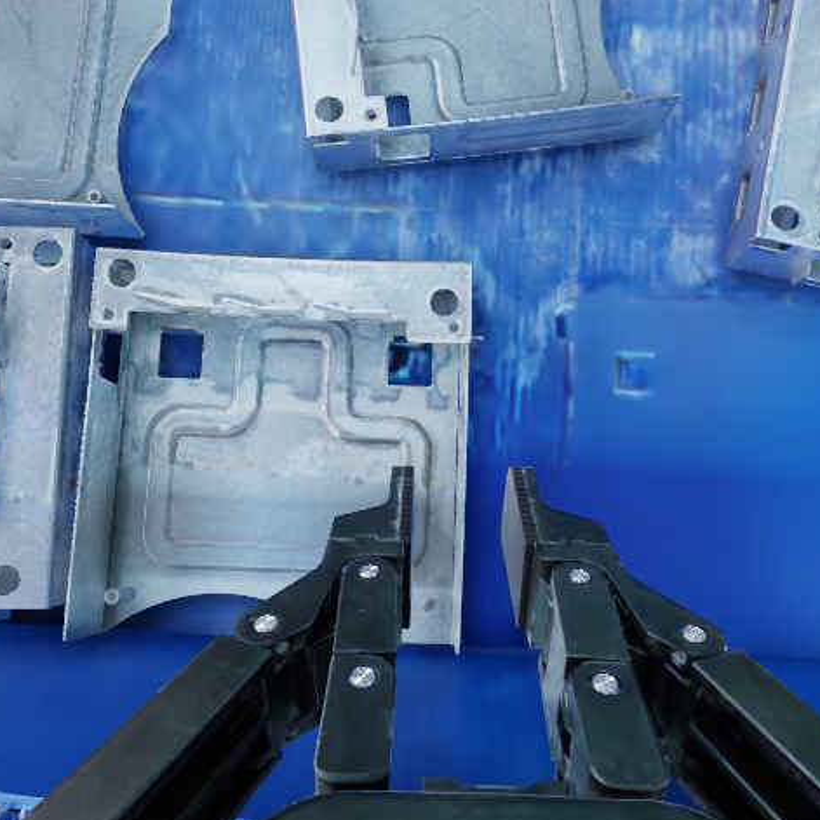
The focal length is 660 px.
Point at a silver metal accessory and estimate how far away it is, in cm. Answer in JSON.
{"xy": [228, 507], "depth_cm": 20.5}
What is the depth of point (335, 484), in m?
0.206
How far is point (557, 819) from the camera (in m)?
0.072
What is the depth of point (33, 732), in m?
0.145
